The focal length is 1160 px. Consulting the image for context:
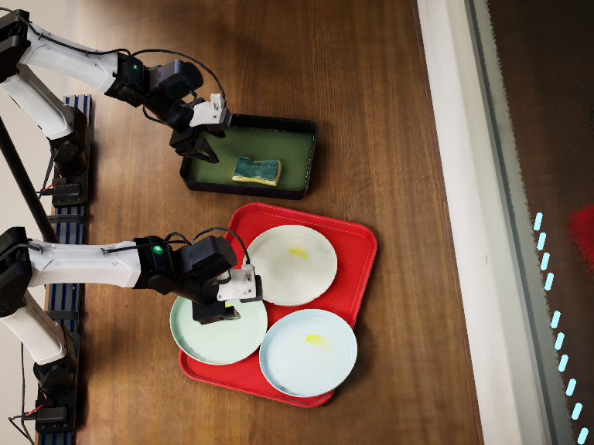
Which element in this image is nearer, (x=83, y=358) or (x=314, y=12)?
(x=83, y=358)

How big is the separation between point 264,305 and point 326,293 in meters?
0.126

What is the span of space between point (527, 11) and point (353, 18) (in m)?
1.071

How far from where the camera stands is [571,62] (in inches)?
54.26

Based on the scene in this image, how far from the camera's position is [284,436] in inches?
82.33

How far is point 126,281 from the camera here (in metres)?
1.867

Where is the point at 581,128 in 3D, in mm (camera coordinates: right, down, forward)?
(331, -109, 1351)

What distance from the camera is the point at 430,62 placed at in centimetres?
249.0

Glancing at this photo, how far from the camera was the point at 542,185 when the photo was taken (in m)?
1.593

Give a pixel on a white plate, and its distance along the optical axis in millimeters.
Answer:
[291,258], 2292 millimeters

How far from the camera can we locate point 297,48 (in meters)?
2.607

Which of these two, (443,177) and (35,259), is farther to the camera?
(443,177)

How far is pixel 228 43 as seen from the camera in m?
2.624

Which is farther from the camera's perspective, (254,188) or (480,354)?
(254,188)

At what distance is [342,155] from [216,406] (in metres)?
0.617

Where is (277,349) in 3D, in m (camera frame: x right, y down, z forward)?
(-0.037, 0.239, 2.181)

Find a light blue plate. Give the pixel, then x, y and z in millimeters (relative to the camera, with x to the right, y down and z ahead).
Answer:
(319, 355), at (42, 248, 2158)

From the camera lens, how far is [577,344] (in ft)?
4.751

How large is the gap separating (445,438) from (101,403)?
63.2cm
